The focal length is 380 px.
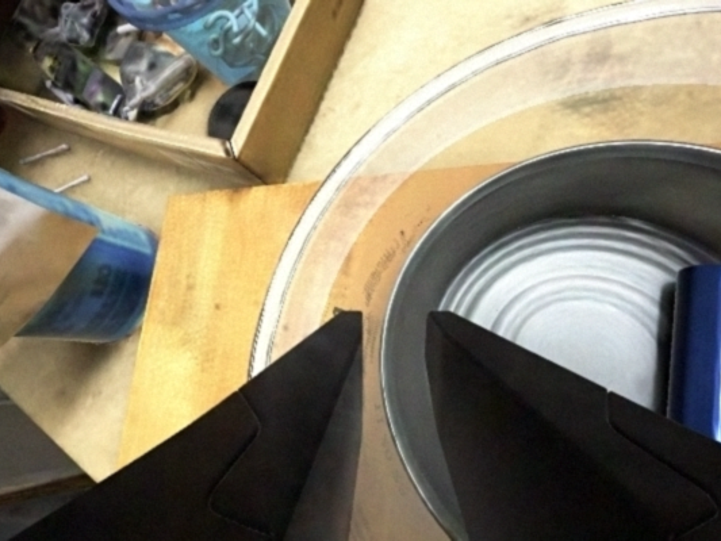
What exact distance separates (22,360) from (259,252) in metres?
0.179

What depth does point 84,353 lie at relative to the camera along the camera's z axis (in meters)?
0.204

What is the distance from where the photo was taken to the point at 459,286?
11.3cm

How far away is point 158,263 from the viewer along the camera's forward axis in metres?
0.174

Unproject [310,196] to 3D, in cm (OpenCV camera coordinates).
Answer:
(-2.0, -3.0, 15.1)

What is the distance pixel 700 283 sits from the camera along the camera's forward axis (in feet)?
0.260

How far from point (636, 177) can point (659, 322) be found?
0.119 ft

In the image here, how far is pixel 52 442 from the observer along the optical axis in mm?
478

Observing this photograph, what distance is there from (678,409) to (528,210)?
0.179 feet

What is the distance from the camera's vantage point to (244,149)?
0.155m

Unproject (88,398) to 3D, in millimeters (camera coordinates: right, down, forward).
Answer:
(-141, 66, 195)

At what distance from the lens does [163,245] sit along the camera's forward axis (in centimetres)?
17.5

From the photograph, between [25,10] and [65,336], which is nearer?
[65,336]

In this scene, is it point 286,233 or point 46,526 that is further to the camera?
point 286,233

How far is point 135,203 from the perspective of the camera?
0.220 metres

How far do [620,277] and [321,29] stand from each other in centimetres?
16.0

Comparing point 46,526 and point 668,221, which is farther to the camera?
point 668,221
